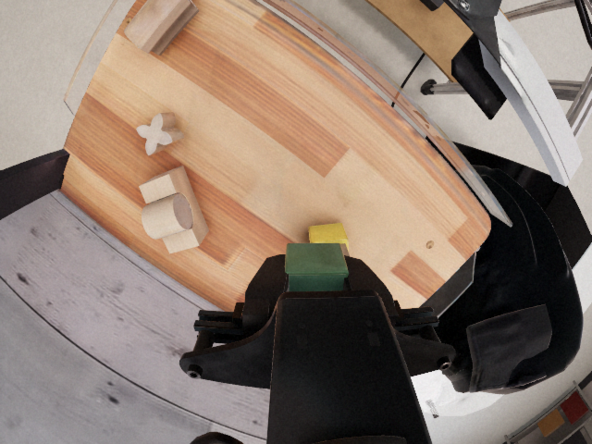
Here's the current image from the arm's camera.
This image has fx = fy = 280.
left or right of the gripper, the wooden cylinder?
Left
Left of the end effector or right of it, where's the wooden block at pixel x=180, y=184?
Left
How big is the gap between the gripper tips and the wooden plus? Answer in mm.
~147 millimetres
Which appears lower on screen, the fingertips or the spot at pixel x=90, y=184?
The fingertips
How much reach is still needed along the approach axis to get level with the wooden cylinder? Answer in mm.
~48 millimetres
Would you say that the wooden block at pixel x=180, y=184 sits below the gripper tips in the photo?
No
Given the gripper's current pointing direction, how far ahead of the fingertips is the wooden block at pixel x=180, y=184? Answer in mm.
~73 millimetres
